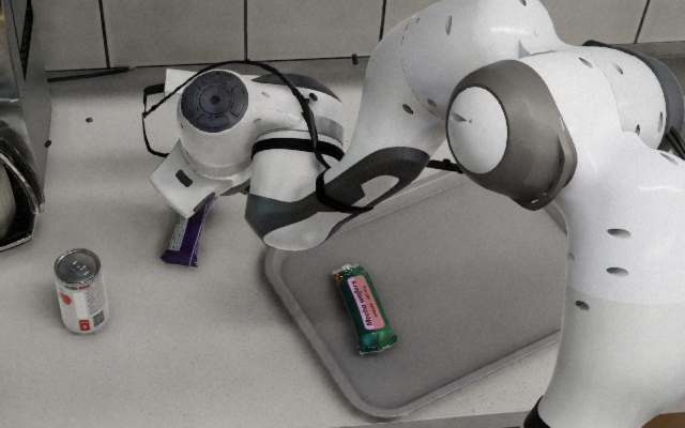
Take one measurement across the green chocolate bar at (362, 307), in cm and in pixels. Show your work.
Actual size ≈ 4.3 cm
Edge pixels: (349, 314), (379, 300)
Apparent size = √((379 − 349)² + (314 − 300)²) = 33 px
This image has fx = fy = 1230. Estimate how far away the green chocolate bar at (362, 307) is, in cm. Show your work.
Depth = focal length × actual size ÷ apparent size = 1230 × 4.3 ÷ 33 = 160.3 cm
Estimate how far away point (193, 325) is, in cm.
153.8
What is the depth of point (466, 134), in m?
0.955
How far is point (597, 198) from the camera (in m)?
0.940
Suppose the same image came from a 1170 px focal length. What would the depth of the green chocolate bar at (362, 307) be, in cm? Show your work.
Depth = focal length × actual size ÷ apparent size = 1170 × 4.3 ÷ 33 = 152.5 cm
